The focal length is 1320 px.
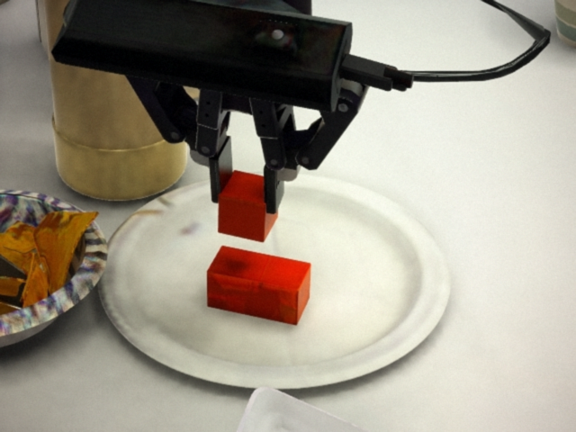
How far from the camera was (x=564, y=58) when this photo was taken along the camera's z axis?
1105 millimetres

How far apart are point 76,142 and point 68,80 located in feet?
0.154

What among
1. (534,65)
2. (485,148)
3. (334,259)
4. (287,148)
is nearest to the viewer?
(287,148)

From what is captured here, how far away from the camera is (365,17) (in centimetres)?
115.7

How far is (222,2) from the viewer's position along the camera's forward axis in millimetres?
602

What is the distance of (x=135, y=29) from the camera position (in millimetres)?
597

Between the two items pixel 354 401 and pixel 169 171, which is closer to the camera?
pixel 354 401

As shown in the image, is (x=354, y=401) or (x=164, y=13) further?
(x=354, y=401)

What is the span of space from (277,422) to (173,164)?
0.967ft

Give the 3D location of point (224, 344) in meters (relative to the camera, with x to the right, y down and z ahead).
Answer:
(-0.038, 0.077, 0.795)

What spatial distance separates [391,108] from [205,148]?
31.7 centimetres

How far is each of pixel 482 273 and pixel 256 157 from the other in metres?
0.202

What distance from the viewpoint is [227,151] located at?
764 millimetres

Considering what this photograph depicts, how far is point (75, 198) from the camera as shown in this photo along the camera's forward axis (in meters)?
0.920

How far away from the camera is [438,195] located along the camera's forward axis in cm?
93.3

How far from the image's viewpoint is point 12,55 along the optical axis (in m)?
1.086

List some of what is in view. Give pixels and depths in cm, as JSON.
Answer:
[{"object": "chip", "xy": [53, 255], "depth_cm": 82.4}, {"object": "long red block", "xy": [269, 284], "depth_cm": 79.7}, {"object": "small red block", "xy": [250, 209], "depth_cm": 76.7}]

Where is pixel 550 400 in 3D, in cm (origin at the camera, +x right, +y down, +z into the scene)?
(15.1, 10.6, 76.4)
